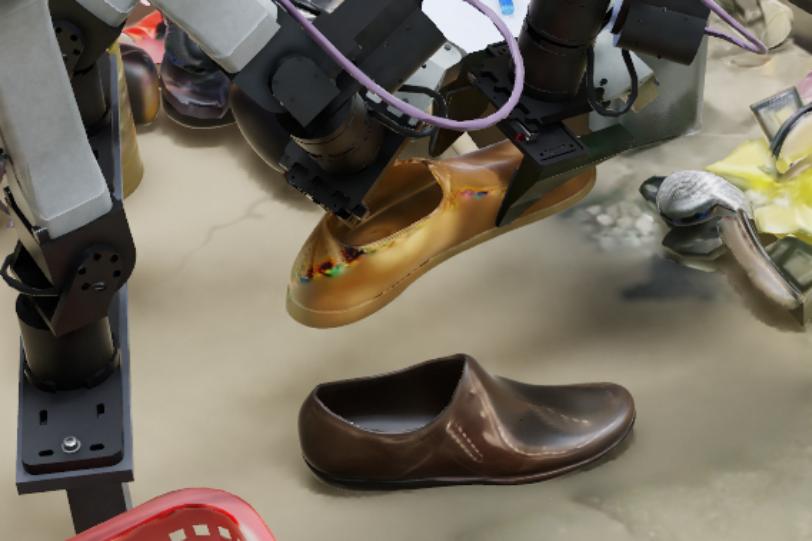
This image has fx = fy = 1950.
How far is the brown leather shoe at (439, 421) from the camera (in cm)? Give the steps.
True span ~ 26.7 cm
Endpoints: (297, 428), (636, 412)
Apparent span = sqrt((636 - 297)**2 + (428 - 412)**2) = 339 px
Distance = focal length * true span / apparent span = 1950 * 26.7 / 339 = 153.6 cm
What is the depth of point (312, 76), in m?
1.314
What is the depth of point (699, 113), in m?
1.867
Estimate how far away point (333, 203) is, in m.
1.460
